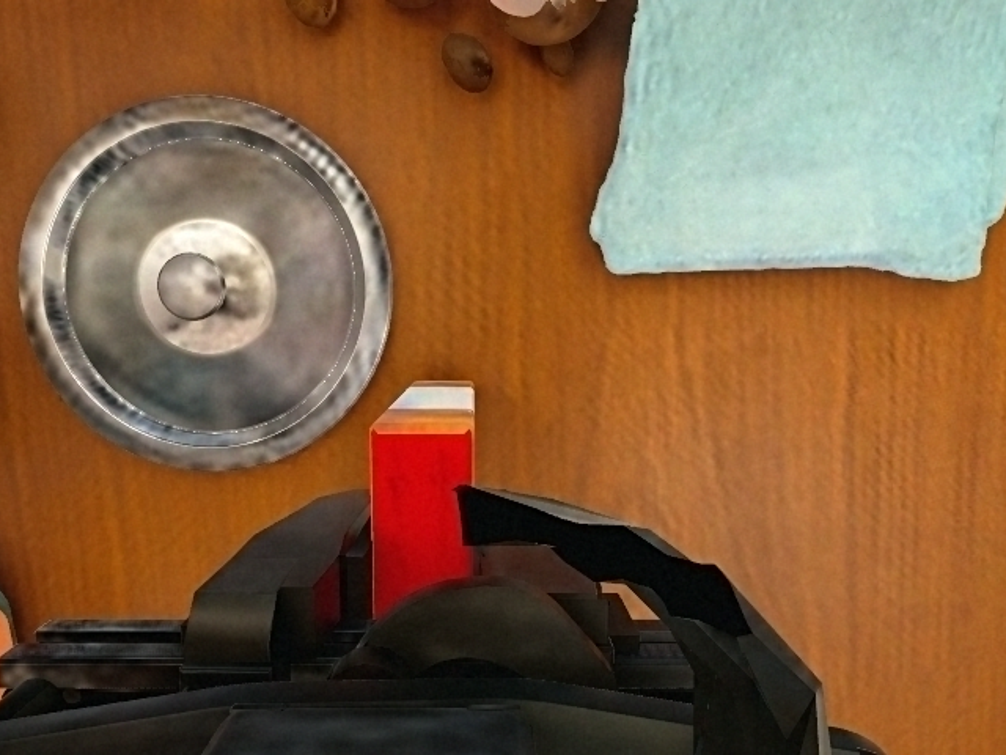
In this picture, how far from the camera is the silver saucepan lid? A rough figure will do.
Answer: 16 centimetres, roughly.
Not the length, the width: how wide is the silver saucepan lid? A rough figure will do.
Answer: 10 centimetres, roughly.
